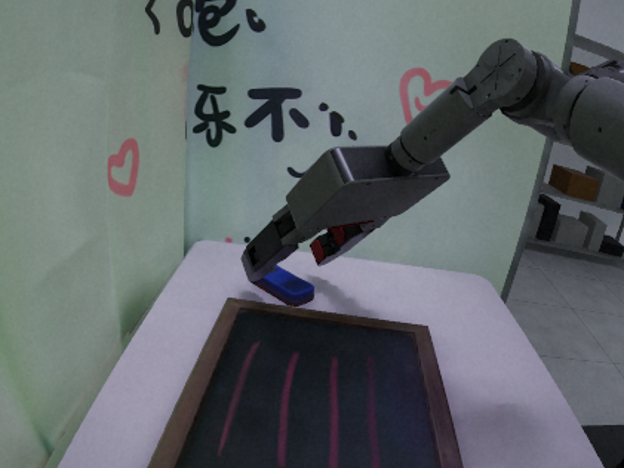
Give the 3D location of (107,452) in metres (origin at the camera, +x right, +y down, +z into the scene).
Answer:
(-0.203, 0.208, 0.370)

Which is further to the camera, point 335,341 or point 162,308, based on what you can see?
point 162,308

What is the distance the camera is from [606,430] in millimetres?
904

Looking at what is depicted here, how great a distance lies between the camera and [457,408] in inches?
19.56

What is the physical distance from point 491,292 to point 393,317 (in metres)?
0.258

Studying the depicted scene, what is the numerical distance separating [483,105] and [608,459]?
951 millimetres

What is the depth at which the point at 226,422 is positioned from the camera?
42.3cm

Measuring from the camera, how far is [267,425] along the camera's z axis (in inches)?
16.83

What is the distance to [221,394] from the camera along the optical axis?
462mm

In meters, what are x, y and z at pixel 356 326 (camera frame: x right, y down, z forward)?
(0.063, 0.132, 0.627)

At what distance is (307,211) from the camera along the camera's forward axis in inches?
19.31

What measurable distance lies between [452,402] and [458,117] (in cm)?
33.8

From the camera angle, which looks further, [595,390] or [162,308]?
[595,390]

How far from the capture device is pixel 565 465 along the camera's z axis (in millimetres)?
407

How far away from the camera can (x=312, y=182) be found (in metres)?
0.476

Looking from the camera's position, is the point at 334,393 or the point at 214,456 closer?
the point at 214,456

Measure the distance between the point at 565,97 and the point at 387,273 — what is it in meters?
0.568
